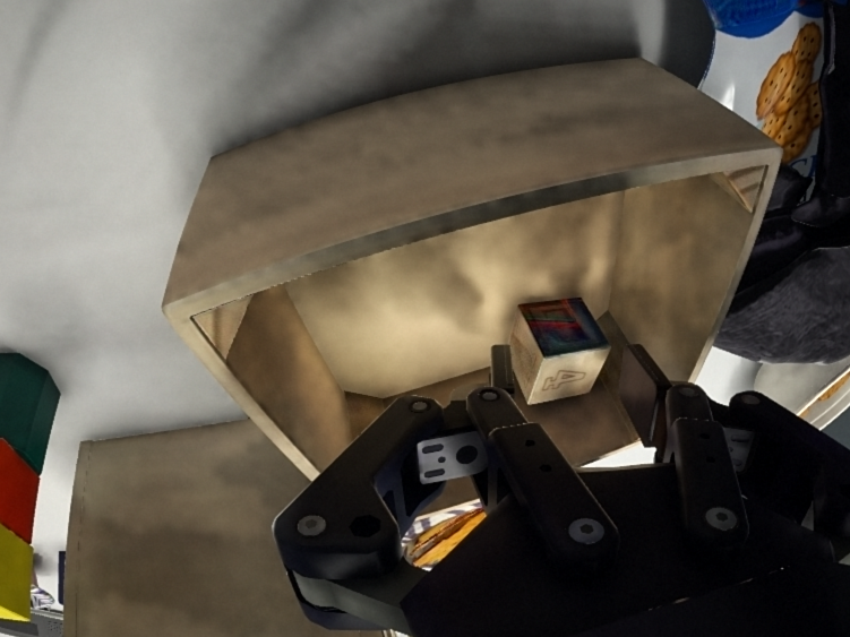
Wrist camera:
| Aim at point column 603, row 226 image vertical direction | up |
| point column 357, row 402 above/below tool axis (wrist cam) | 0.024 m down |
| forward gap from the gripper tips along the gripper's axis to point column 603, row 226 | 0.015 m |
| point column 603, row 226 horizontal side vs hand | right |
| point column 357, row 402 z distance from camera | 0.191 m |
